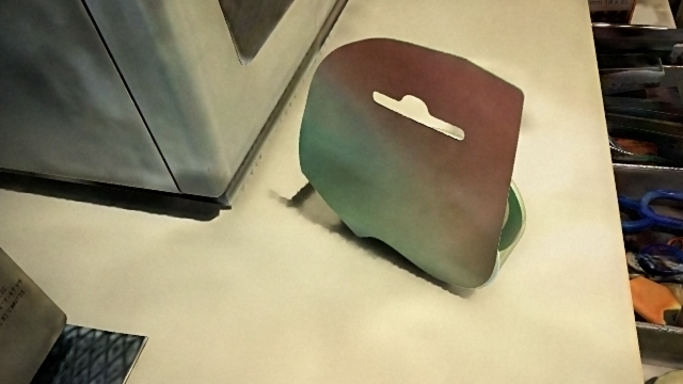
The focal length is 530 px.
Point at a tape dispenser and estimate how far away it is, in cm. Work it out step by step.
Pixel: (379, 153)
Opposite edges: (308, 91), (525, 207)
Size in the image = √((525 − 308)² + (207 − 91)²) = 246 px
Real size ≈ 9.0 cm
Distance from the camera = focal length × real size ÷ size in the image = 530 × 9.0 ÷ 246 = 19.4 cm
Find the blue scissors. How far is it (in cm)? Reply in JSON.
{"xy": [631, 203], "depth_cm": 45.6}
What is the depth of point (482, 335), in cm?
20.3
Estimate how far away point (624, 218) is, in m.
0.47
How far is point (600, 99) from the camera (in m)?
0.29
